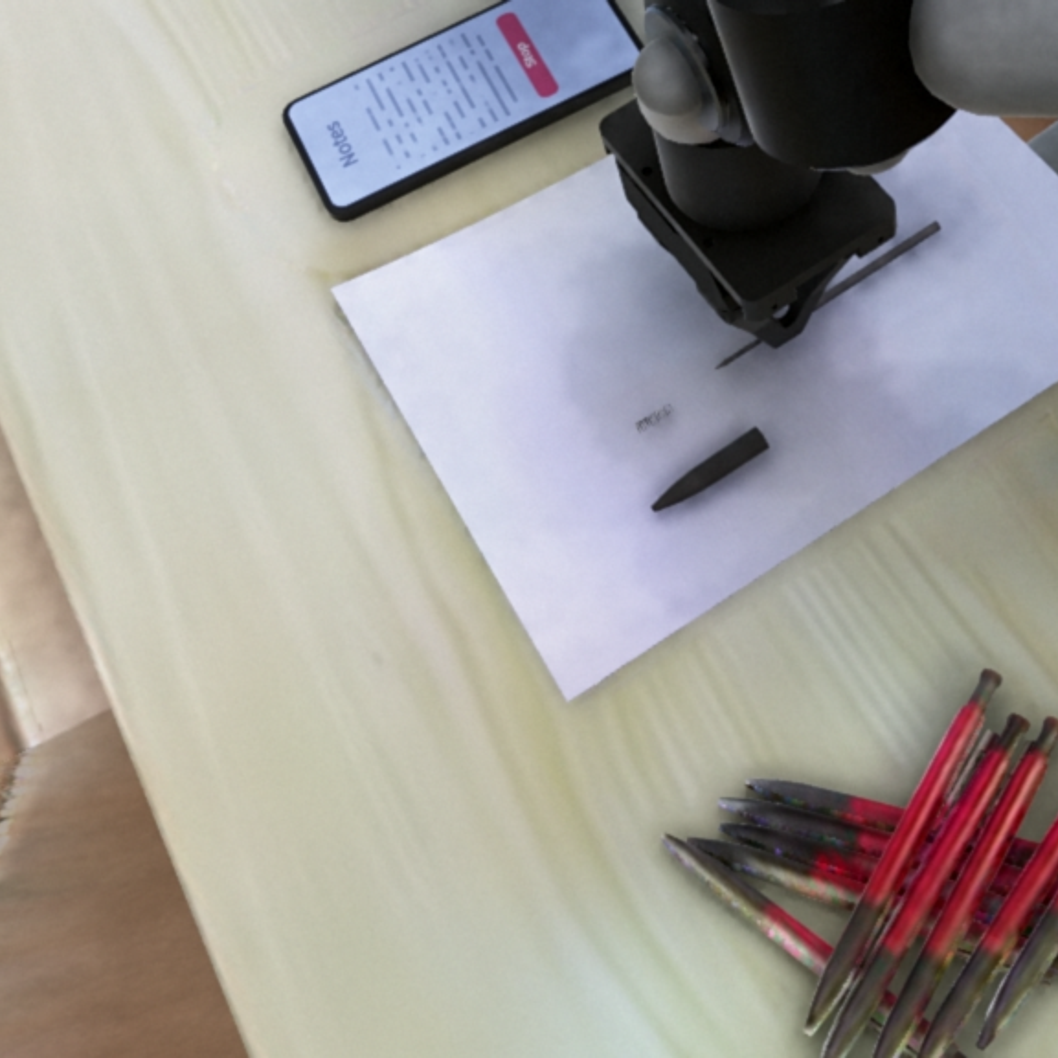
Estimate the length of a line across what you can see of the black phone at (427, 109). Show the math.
Actual span ≈ 15.9 cm
Endpoints: (305, 168), (624, 16)
Span in pixels = √((624 - 305)² + (168 - 16)²) = 353 px
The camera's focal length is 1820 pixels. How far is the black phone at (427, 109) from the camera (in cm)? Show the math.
Depth = focal length × actual span / span in pixels = 1820 × 15.9 / 353 = 82.0 cm
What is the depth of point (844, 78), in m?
0.469
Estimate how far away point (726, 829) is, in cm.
64.9
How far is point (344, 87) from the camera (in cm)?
82.9
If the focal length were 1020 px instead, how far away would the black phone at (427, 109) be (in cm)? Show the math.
Depth = focal length × actual span / span in pixels = 1020 × 15.9 / 353 = 45.9 cm
